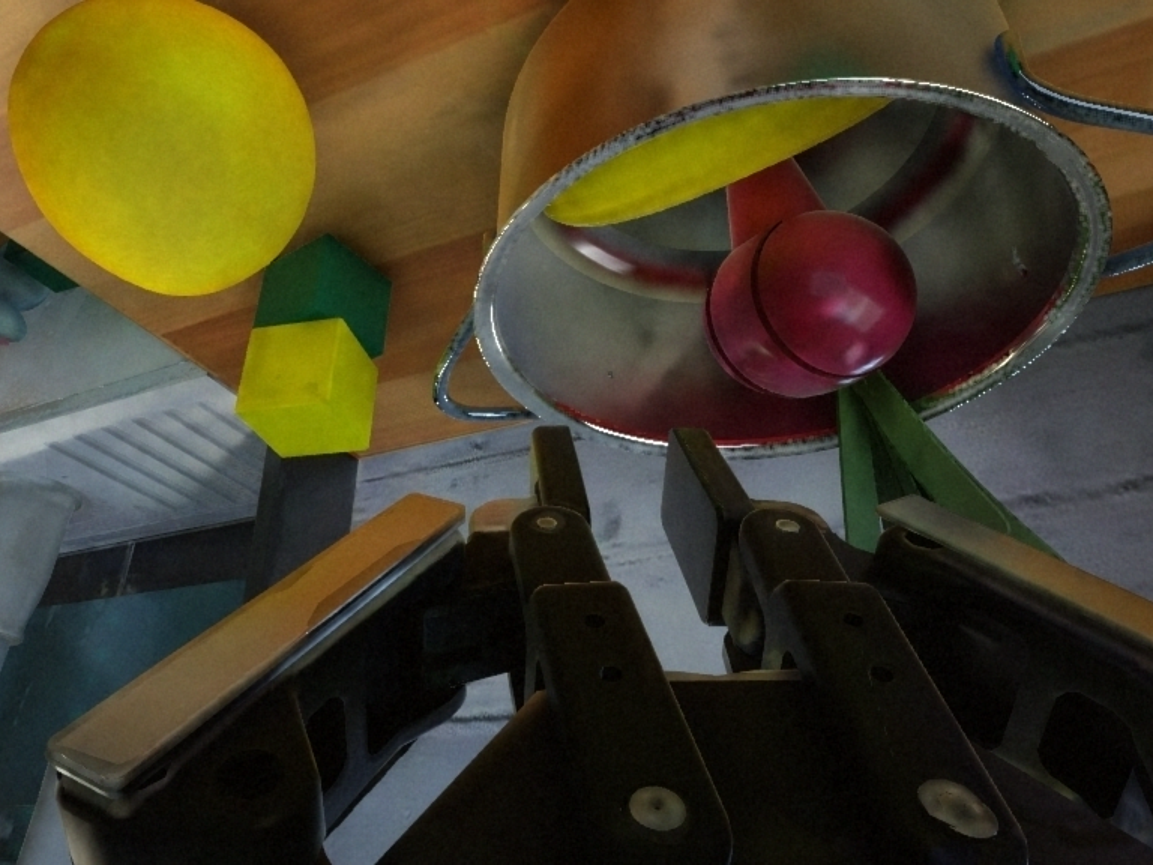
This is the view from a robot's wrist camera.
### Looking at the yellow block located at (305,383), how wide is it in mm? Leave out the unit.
42

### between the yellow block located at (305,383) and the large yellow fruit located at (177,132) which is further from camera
yellow block

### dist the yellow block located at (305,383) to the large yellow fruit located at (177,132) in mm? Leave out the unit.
83

